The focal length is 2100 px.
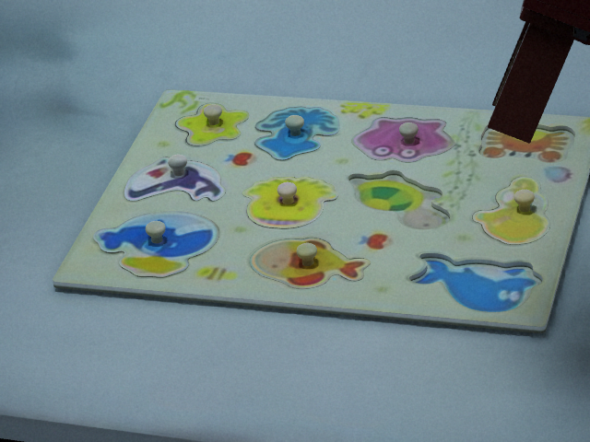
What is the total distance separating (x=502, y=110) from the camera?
1.079 m

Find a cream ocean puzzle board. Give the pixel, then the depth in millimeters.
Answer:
(500, 280), 1219 millimeters

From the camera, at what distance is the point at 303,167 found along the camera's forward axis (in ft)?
4.364

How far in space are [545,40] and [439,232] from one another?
8.90 inches

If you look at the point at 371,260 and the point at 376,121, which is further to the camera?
the point at 376,121

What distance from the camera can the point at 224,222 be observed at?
1.286 m

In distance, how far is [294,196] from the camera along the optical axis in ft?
4.274

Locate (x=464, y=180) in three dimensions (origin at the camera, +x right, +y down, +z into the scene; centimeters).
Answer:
(10.5, -2.5, 130.2)

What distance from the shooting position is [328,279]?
1.227 meters

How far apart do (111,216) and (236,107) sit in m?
0.142

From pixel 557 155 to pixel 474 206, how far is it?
80mm

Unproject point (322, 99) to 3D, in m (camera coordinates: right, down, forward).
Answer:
(0.018, -0.081, 1.397)

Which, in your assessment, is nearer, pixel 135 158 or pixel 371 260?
pixel 371 260

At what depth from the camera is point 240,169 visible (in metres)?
1.334

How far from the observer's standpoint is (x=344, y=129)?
4.474 ft

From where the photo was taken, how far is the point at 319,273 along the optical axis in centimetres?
123.3

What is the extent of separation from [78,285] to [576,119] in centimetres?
34.3

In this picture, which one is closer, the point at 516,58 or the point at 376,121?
the point at 516,58
